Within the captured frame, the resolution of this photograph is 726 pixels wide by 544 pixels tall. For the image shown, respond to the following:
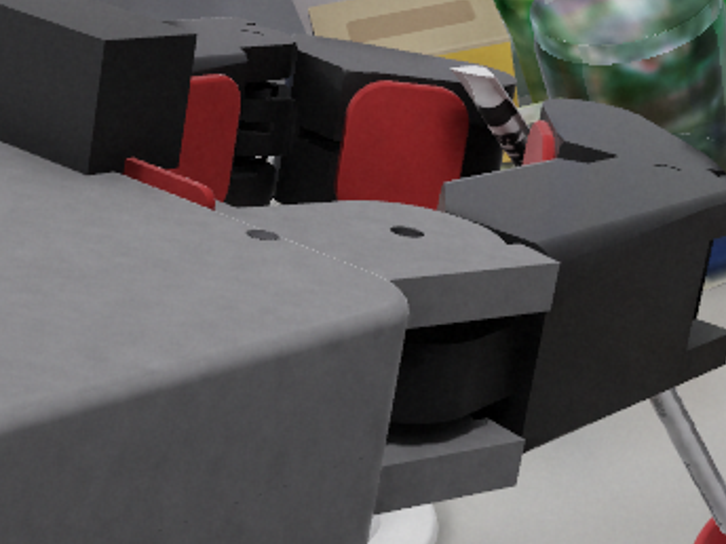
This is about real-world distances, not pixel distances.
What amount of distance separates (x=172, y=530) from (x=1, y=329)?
0.112 ft

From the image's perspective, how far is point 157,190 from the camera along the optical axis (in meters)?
0.329

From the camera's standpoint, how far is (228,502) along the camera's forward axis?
271mm

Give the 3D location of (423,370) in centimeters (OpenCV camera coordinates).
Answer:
(1.0, 1.6, 32.6)

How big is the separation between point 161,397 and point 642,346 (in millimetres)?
153

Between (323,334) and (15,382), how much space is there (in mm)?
51

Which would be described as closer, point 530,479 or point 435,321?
point 435,321

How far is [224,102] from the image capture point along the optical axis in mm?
445

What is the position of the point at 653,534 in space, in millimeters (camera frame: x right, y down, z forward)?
(115, 104, 789)

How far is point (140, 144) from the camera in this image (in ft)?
1.109

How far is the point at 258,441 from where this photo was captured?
0.893 feet

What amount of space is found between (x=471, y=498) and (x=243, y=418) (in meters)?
0.574

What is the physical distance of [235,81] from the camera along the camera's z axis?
44.9 cm

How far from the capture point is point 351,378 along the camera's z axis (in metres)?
0.285

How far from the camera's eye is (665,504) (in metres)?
0.801

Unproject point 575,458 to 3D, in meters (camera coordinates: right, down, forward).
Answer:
(0.089, 0.078, 0.838)

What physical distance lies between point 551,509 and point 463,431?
482 millimetres

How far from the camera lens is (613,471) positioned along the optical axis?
0.825 m
